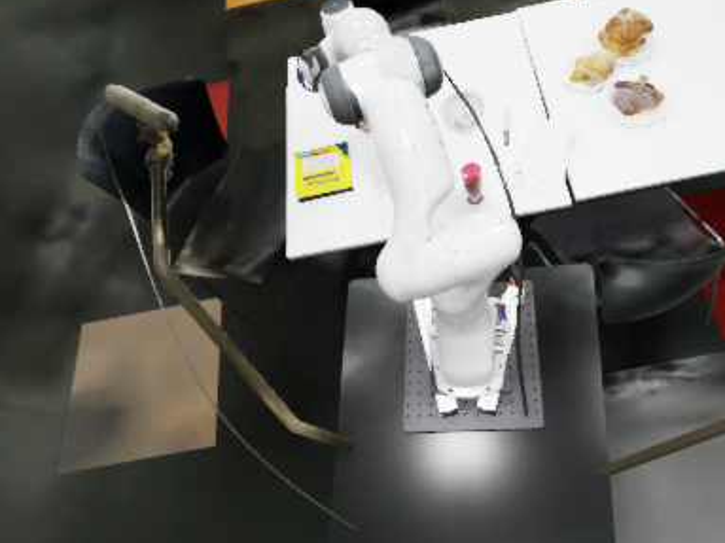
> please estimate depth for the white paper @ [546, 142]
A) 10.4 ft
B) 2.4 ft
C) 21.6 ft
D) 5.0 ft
D) 5.0 ft
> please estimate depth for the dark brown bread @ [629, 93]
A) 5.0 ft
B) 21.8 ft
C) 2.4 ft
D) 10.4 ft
A) 5.0 ft
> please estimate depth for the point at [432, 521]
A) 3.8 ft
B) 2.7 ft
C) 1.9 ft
A) 3.8 ft
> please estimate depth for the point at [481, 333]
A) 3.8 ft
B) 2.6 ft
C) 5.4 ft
A) 3.8 ft
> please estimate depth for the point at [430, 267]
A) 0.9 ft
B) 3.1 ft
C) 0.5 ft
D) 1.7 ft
B) 3.1 ft
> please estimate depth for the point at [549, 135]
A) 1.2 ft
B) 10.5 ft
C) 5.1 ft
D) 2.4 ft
C) 5.1 ft
